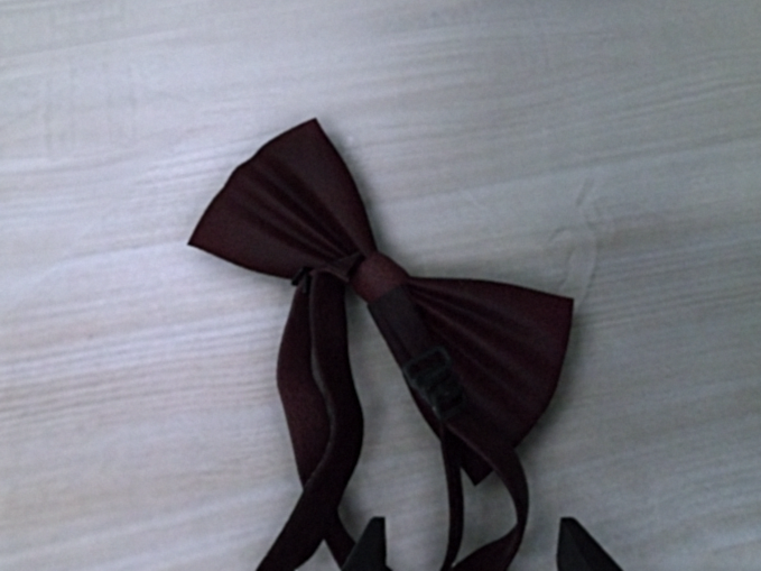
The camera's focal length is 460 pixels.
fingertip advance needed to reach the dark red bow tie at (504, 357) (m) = 0.03
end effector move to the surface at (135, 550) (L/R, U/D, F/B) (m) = left: 0.10, down: 0.03, forward: 0.02
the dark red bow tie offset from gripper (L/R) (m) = right: 0.01
